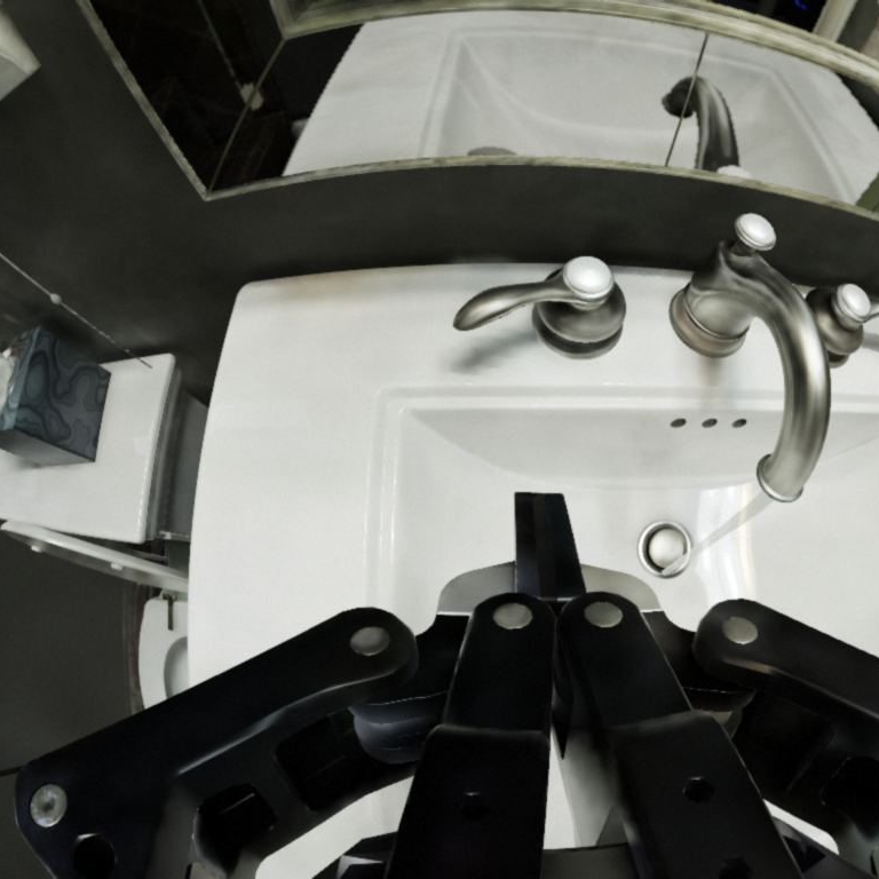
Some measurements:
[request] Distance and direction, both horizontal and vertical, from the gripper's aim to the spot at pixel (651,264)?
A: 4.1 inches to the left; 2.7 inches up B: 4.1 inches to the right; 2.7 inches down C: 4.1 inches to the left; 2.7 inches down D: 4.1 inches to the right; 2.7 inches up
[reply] D
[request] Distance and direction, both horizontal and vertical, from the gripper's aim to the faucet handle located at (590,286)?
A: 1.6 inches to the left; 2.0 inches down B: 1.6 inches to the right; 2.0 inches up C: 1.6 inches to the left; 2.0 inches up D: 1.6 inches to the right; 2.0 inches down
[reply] B
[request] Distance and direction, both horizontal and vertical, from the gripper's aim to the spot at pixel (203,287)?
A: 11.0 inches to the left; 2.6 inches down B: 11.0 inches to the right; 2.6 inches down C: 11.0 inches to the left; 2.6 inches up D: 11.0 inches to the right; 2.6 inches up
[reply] C
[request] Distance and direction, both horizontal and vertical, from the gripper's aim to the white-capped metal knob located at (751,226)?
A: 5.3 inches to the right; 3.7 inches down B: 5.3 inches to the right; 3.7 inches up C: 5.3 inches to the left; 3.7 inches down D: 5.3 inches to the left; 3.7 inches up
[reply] B
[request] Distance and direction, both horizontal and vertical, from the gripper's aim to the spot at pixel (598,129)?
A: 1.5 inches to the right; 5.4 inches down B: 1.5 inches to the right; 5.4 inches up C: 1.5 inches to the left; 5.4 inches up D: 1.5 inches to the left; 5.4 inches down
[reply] B
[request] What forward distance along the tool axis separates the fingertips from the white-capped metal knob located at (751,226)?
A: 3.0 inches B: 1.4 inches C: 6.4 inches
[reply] C
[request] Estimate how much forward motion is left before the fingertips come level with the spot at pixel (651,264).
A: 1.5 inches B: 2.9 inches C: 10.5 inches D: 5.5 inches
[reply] C
